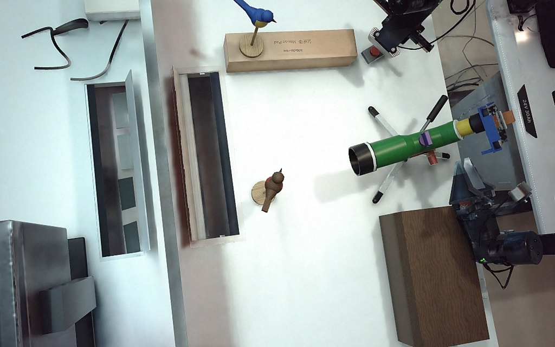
In this image, the depth of the blue bracket at pixel column 478, row 120 is roughly 89.8 cm.
The distance from the camera to the tripod at pixel column 433, row 161 is 99.1 cm.
The distance of the brown cardboard box at pixel column 315, row 45 from the spot at column 143, row 6 is about 45.1 cm.
Relative to the camera, the spot at column 37, row 74 sits at a depth of 99.7 cm.
